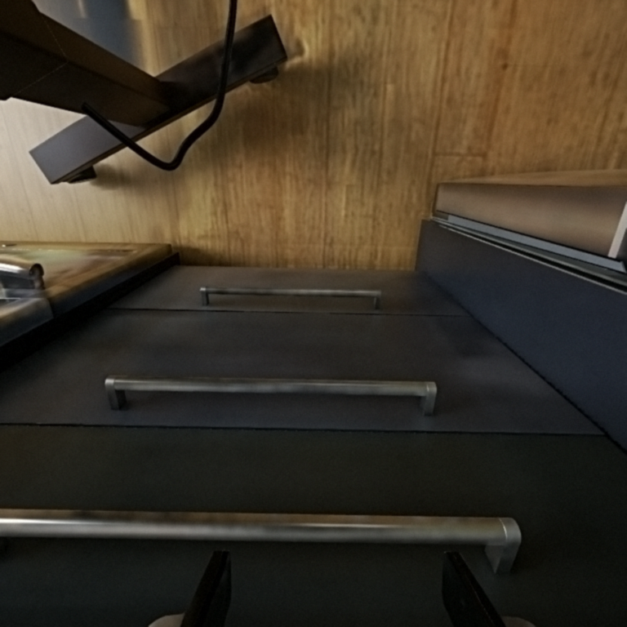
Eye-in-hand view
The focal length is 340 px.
the drawer at <161, 294> z distance from camera ... 68.4 cm
point-to-point distance the drawer at <161, 294>–point <400, 29> ... 79.7 cm
dist point <526, 140> to point <588, 429> ... 80.2 cm
estimated depth of point <400, 29> ... 76.7 cm
distance from point <525, 326> to point <153, 616> ... 49.6 cm
point <153, 616> depth estimate ... 18.6 cm
